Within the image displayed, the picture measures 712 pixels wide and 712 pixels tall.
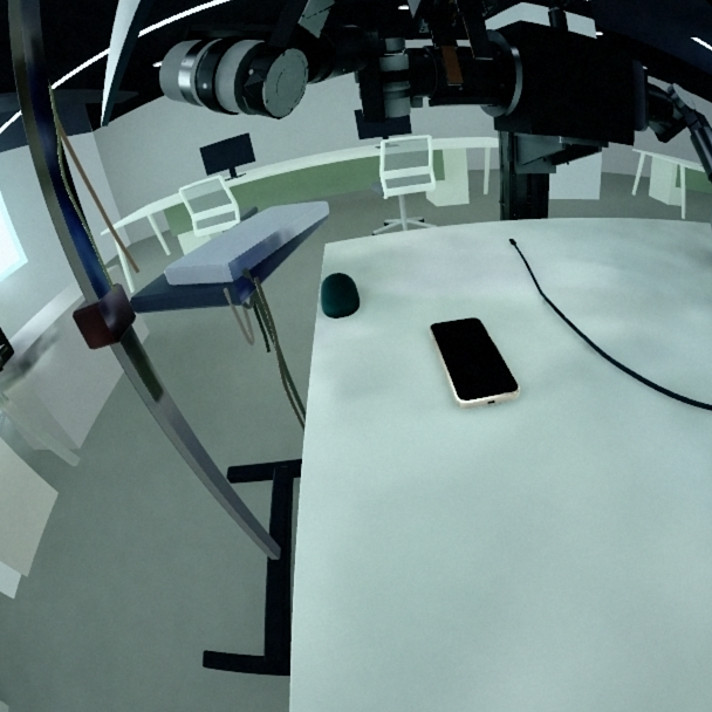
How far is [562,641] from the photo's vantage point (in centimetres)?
15.4

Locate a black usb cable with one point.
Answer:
[607,356]

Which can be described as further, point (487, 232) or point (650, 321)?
point (487, 232)

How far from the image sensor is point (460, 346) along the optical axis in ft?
1.347

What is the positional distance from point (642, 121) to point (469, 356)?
80.0 centimetres

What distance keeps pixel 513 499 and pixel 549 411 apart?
4.48 inches

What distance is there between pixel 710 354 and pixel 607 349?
0.198 m

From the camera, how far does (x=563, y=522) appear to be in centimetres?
22.8

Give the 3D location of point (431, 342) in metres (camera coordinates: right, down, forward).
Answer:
(0.098, -0.018, 0.445)

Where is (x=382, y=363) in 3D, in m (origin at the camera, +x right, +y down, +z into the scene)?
(0.032, 0.009, 0.427)

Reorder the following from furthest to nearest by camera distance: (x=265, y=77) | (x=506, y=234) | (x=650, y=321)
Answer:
1. (x=506, y=234)
2. (x=650, y=321)
3. (x=265, y=77)

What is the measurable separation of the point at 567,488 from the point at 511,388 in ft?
0.410

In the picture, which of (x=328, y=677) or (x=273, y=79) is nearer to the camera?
(x=328, y=677)

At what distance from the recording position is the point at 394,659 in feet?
0.568

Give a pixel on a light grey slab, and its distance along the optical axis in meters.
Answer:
[274, 220], 0.509 meters

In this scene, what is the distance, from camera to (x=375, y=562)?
0.778ft

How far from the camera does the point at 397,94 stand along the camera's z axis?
514 mm

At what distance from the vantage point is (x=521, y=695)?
0.132 metres

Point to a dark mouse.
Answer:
(331, 294)

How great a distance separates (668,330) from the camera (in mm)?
378

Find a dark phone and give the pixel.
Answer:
[461,346]
